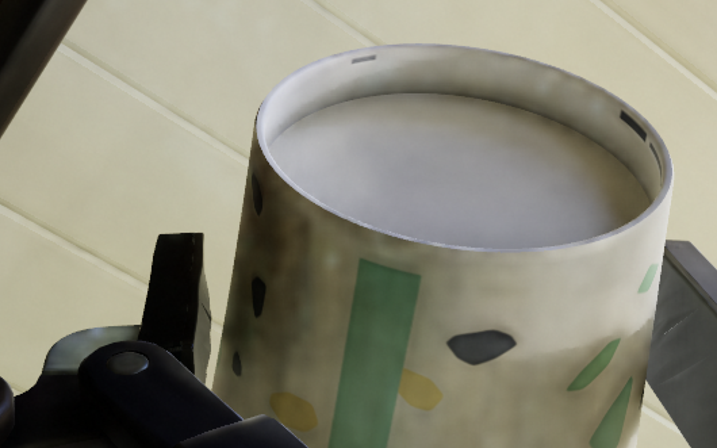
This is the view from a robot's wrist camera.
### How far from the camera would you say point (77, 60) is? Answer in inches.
18.8 in.

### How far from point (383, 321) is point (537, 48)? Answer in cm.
42.3 cm.

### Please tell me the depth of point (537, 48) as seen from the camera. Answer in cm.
53.0 cm.

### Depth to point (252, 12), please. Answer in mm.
489 mm.

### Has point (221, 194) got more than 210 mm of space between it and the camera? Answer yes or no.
Yes.

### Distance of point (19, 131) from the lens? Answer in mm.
480 mm.

